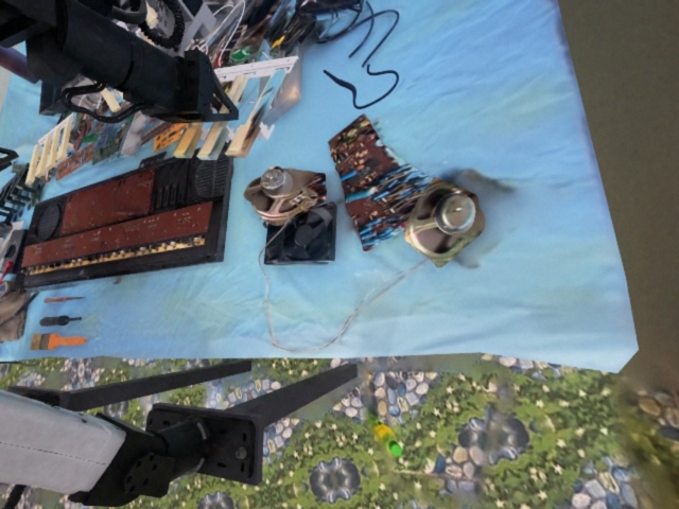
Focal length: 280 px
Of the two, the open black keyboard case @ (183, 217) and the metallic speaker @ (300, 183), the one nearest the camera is the metallic speaker.
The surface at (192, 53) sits 31.4 cm from the camera.
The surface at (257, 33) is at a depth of 54.3 cm.
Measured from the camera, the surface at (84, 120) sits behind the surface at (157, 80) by 41.9 cm.
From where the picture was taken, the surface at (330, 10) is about 47.7 cm away.
